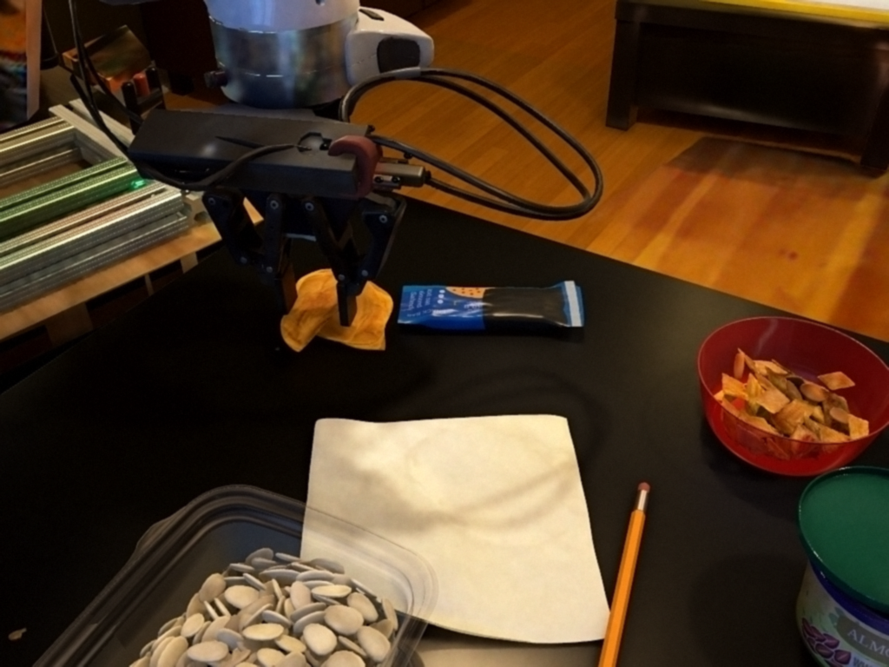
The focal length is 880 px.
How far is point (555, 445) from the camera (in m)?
0.564
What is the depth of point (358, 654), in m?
0.396
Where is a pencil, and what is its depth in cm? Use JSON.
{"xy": [635, 536], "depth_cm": 50.2}
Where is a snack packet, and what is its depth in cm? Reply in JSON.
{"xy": [484, 314], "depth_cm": 65.6}
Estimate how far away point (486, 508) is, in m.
0.528
